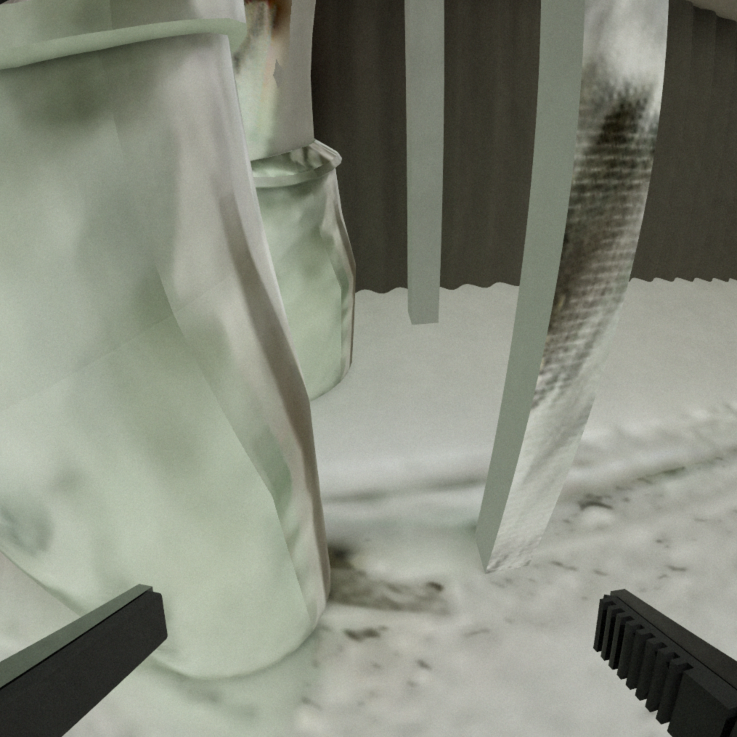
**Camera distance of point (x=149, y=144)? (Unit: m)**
0.140 m.

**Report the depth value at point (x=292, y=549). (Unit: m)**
0.294 m.

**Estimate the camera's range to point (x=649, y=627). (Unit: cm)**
5.8 cm.

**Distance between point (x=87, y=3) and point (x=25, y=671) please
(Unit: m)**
0.166 m.

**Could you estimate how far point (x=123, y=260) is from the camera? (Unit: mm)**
149 mm.

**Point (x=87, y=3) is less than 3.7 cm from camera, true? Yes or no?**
No.

